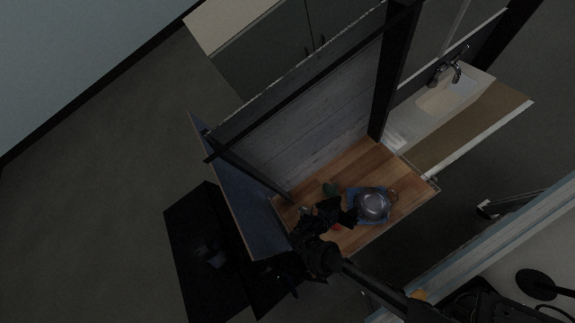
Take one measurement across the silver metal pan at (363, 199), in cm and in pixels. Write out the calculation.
Real size ≈ 9.3 cm
Opposite edges: (363, 219), (379, 189)
Apparent size = √((379 - 363)² + (219 - 189)²) = 34 px
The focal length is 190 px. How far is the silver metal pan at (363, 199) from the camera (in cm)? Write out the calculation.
Distance = focal length × real size / apparent size = 190 × 9.3 / 34 = 52.0 cm
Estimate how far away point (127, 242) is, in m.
1.418
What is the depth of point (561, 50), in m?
0.995
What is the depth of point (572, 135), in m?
0.855
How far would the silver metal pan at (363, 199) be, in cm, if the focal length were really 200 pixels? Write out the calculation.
Distance = focal length × real size / apparent size = 200 × 9.3 / 34 = 54.7 cm
